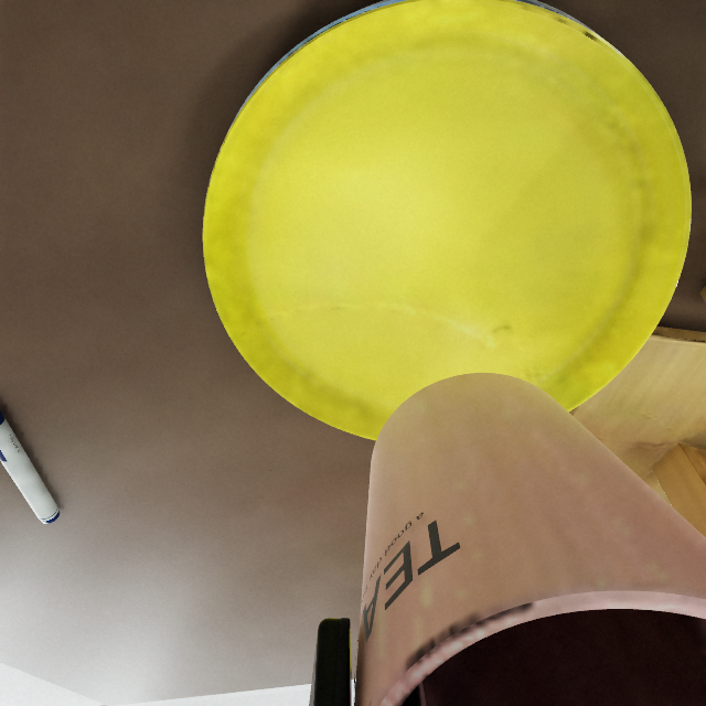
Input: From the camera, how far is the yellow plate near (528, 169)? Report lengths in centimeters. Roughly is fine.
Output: 16
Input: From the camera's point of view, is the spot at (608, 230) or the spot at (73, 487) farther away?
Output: spot at (73, 487)
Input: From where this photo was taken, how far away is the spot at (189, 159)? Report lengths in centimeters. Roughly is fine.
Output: 19
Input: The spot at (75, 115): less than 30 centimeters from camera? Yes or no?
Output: Yes.
